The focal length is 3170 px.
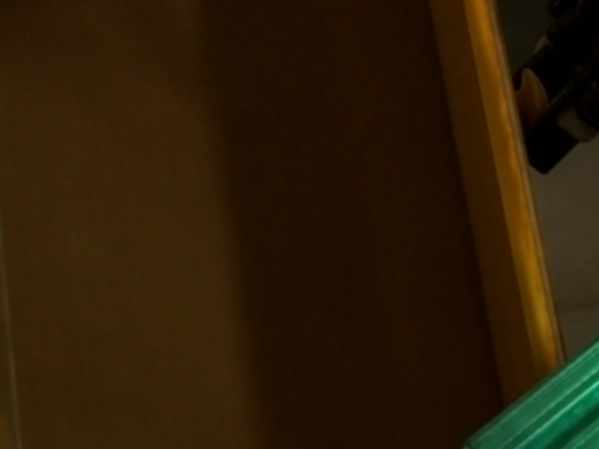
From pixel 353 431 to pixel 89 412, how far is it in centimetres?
13.0

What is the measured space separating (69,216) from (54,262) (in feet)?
0.091

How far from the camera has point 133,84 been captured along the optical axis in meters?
1.657

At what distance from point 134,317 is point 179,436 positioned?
0.072 meters

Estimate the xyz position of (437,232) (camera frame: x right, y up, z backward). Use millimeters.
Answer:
(70, -4, -1597)

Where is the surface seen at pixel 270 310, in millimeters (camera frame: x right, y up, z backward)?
(-15, -43, -1577)

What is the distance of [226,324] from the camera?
1.574m

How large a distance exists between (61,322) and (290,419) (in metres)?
0.128

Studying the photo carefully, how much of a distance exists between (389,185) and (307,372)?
0.385 feet

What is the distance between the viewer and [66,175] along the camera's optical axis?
1.628 metres

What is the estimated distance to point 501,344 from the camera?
4.963ft

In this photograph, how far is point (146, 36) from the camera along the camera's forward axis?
5.494 feet

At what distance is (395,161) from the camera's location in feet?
5.322

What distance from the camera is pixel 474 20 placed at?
1.462 meters

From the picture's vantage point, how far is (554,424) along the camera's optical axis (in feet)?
3.504

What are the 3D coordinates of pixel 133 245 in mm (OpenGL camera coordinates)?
(-84, -11, -1602)

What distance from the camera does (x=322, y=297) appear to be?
157.9cm
